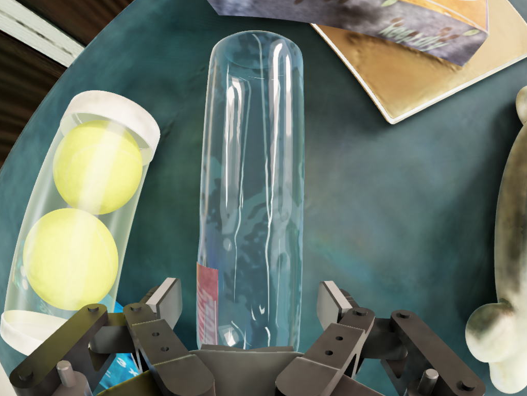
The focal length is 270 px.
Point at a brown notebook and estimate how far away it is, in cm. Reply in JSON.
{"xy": [393, 89], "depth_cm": 15.4}
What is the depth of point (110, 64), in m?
0.22
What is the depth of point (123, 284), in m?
0.20
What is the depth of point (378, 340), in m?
0.09
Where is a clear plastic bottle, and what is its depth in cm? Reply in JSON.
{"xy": [251, 120], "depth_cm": 12.4}
